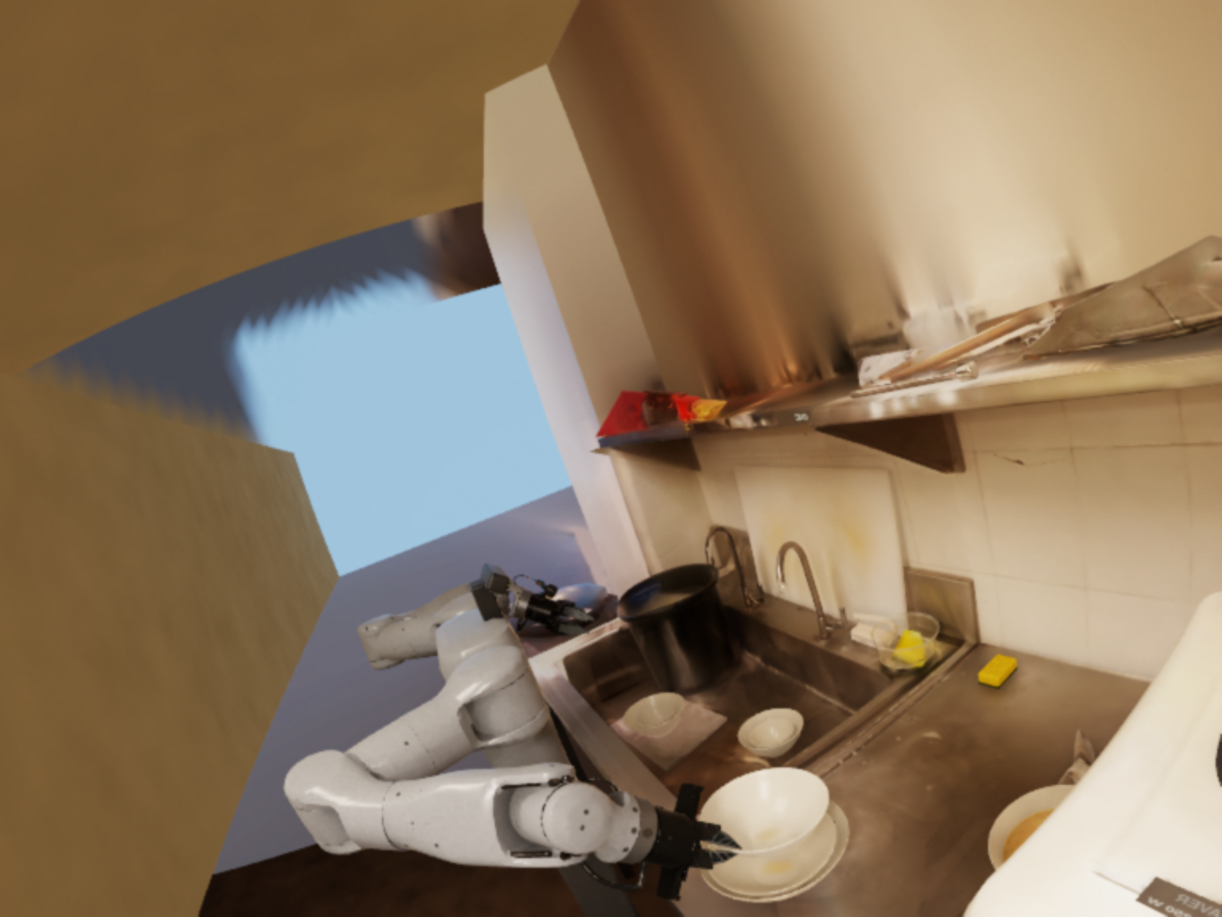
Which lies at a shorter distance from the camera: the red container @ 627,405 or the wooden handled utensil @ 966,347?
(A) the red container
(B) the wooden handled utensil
(B) the wooden handled utensil
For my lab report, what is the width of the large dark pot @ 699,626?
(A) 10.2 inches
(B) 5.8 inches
(A) 10.2 inches
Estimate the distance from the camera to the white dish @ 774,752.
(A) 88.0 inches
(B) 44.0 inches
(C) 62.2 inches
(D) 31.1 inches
(B) 44.0 inches
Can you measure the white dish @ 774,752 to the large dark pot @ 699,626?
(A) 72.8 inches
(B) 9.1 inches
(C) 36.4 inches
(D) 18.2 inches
(D) 18.2 inches
